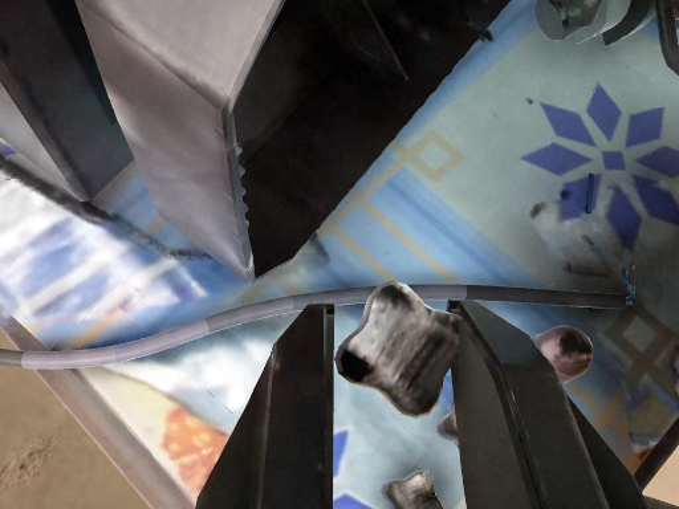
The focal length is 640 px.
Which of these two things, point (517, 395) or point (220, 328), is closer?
point (517, 395)

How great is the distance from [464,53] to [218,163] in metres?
0.200

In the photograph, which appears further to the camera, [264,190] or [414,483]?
[264,190]

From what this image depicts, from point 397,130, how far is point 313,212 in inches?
2.24

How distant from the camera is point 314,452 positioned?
74 millimetres

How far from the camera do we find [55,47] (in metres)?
0.193

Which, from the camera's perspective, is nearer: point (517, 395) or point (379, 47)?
point (517, 395)

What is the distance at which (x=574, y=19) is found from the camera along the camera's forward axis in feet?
0.926

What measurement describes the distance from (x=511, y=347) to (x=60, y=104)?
18.0 centimetres

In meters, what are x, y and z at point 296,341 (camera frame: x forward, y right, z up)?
(0.095, -0.006, -0.013)

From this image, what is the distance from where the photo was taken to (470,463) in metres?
0.096

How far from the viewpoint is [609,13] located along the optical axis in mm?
284

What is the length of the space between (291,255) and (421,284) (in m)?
0.056

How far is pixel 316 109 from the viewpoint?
294mm

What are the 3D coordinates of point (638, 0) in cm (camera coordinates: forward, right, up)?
(28.8, 13.5, 11.4)

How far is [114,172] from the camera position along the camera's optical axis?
0.269m

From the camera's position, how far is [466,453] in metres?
0.098
